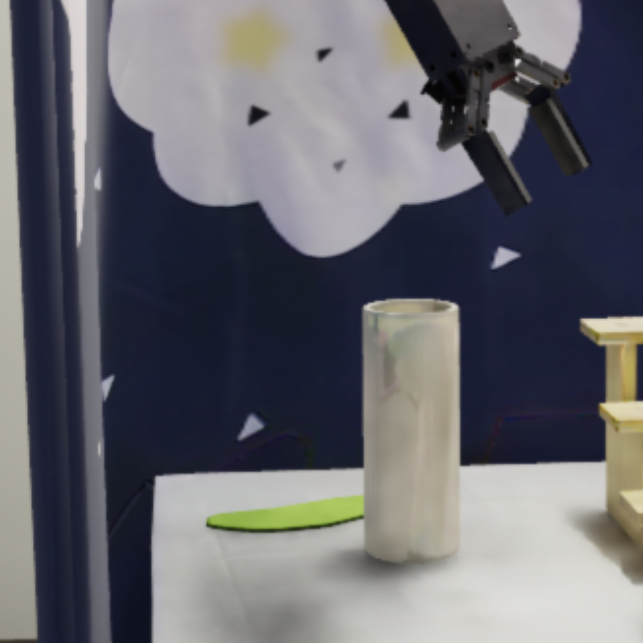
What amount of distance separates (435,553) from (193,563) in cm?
19.4

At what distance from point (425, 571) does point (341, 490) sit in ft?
0.82

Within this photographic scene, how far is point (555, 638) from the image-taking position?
131.7cm

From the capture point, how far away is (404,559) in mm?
1484

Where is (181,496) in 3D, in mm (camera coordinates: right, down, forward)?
(-128, 160, 1693)

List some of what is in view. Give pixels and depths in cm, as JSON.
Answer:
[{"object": "white cylindrical vase", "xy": [415, 364], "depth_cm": 145.6}]

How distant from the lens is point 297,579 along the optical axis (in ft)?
4.76

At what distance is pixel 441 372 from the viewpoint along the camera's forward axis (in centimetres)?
146.5

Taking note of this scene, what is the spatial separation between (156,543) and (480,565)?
0.27 meters

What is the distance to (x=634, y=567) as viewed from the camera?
1476 millimetres

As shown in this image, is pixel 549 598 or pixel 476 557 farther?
pixel 476 557

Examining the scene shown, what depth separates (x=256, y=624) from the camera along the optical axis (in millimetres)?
1349

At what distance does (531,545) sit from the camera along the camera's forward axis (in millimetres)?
1535

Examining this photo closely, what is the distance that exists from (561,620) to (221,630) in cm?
24.6

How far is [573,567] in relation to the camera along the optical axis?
1.48 metres

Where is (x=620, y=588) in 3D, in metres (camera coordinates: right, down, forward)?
(0.227, 0.203, 1.424)
